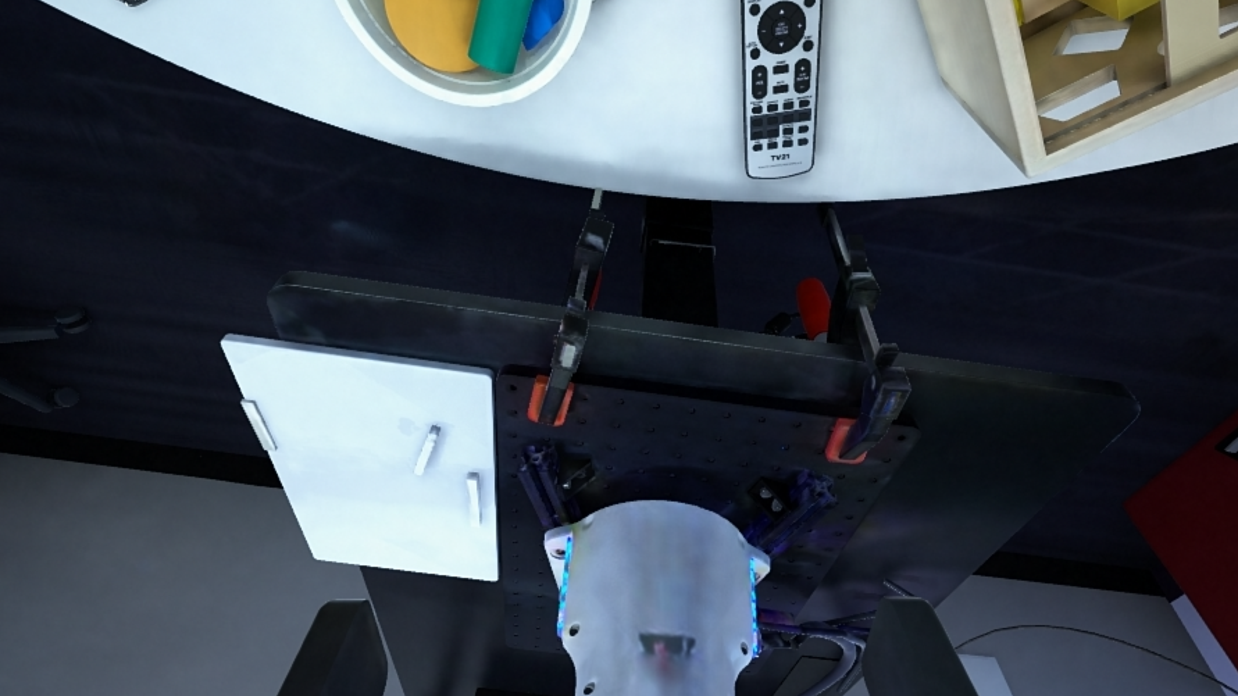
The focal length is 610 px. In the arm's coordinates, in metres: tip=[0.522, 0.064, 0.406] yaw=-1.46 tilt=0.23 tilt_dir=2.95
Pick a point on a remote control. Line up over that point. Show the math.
Remote control: pixel (791, 102)
Spot straight below the gripper: (666, 22)
Gap right in the image ≈ 0.087 m
Gap up in the image ≈ -0.040 m
Image right, in the arm's axes = (cos(yaw), sin(yaw)) = (cos(-1.46), sin(-1.46)) = (0.111, -0.994)
Image up, in the arm's axes = (-sin(yaw), cos(yaw)) = (0.994, 0.111)
Move = gap right * image right + gap up * image up = 0.087 * (0.111, -0.994) + (-0.040) * (0.994, 0.111) = (-0.030, -0.091) m
New position = tip + move = (0.522, 0.064) + (-0.030, -0.091) = (0.492, -0.027) m
Length of the move = sqrt((-0.030)^2 + (-0.091)^2) = 0.096 m
Lined up already (within 0.02 m)? 0.096 >= 0.02, so no
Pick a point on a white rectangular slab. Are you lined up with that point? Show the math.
White rectangular slab: pixel (385, 428)
Spot straight below the gripper: (666, 22)
Gap right in the image ≈ -0.200 m
Gap up in the image ≈ -0.246 m
Image right, in the arm's axes = (cos(yaw), sin(yaw)) = (cos(-1.46), sin(-1.46)) = (0.111, -0.994)
Image up, in the arm's axes = (-sin(yaw), cos(yaw)) = (0.994, 0.111)
Move = gap right * image right + gap up * image up = -0.200 * (0.111, -0.994) + (-0.246) * (0.994, 0.111) = (-0.267, 0.171) m
New position = tip + move = (0.522, 0.064) + (-0.267, 0.171) = (0.255, 0.235) m
Length of the move = sqrt((-0.267)^2 + 0.171^2) = 0.317 m
Lined up (within 0.02 m)? 0.317 >= 0.02, so no
